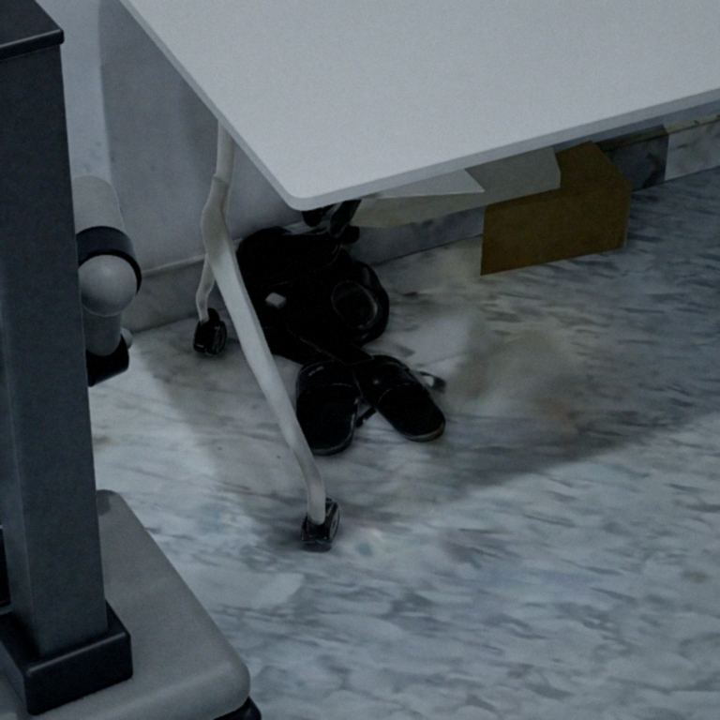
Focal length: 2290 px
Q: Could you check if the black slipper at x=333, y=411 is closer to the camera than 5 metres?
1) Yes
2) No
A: 1)
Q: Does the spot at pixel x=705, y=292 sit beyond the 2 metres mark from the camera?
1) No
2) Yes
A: 2)
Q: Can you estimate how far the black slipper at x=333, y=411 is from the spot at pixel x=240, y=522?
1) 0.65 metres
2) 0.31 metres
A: 2)
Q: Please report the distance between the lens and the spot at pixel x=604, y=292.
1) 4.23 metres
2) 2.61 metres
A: 1)
